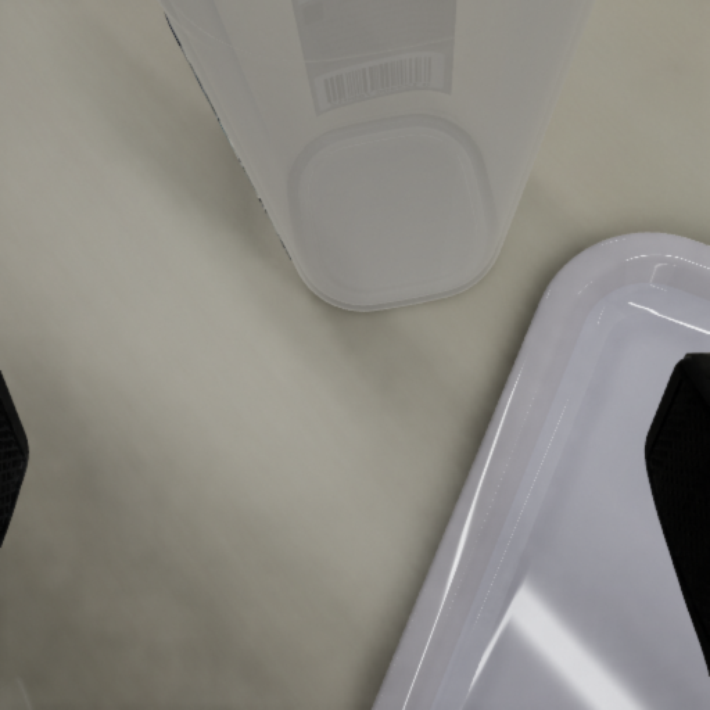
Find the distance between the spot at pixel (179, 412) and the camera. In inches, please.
9.1 in

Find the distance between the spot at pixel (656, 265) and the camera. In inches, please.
8.7 in

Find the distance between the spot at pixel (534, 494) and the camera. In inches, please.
8.5 in

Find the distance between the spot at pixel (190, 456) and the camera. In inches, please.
8.9 in

